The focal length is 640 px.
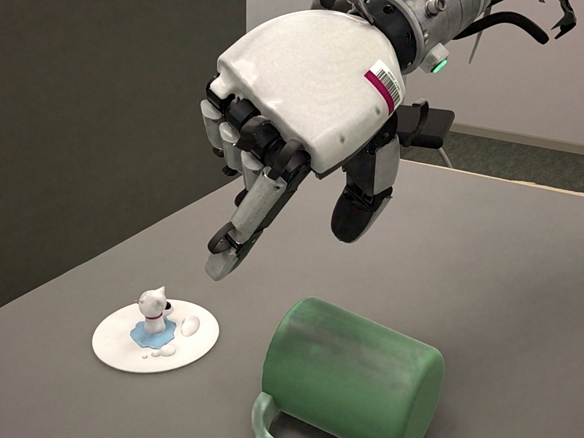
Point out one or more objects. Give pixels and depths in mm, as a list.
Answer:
- green cup [374, 366]: 410 mm
- white oval disc [179, 345]: 542 mm

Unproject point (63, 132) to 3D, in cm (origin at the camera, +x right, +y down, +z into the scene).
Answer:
(-30.5, -11.5, 85.8)

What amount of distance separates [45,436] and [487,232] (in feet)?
1.754

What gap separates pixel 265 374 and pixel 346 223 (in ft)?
0.392

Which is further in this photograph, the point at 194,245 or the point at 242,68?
the point at 194,245

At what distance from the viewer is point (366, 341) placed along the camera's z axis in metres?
0.424

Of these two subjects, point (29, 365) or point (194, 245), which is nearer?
point (29, 365)

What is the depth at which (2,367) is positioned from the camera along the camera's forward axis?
51.7 centimetres

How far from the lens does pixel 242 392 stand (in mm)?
497

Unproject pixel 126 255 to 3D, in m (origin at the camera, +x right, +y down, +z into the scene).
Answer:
(-0.177, 0.039, 0.691)

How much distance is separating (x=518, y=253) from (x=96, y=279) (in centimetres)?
45.5

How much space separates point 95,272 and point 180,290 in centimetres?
9.7

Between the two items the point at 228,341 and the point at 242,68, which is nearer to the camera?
the point at 242,68

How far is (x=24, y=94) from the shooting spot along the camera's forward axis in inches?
31.20

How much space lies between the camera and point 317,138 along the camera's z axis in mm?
341

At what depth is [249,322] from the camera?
584mm

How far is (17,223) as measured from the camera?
0.828m

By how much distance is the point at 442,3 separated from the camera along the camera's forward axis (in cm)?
37.8
